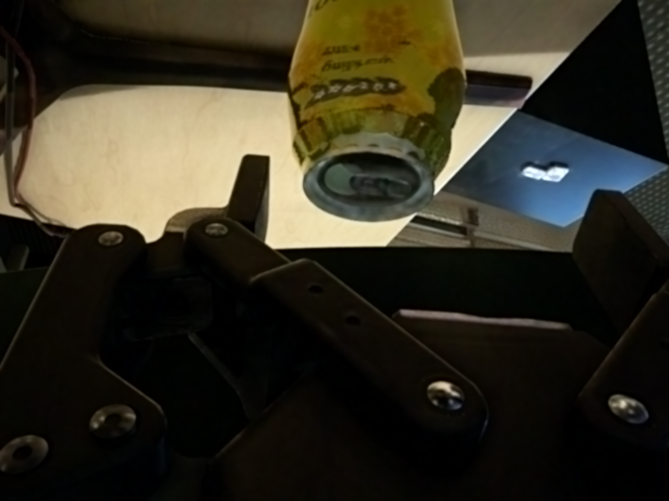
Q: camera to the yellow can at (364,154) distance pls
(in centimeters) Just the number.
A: 22.7
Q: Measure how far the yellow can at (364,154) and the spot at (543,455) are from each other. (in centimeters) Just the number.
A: 16.2
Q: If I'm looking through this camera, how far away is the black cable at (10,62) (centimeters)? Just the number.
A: 33.0
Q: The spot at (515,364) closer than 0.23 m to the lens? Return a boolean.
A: true
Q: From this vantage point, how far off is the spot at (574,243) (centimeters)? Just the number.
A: 16.7
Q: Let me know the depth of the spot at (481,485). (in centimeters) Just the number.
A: 7.3
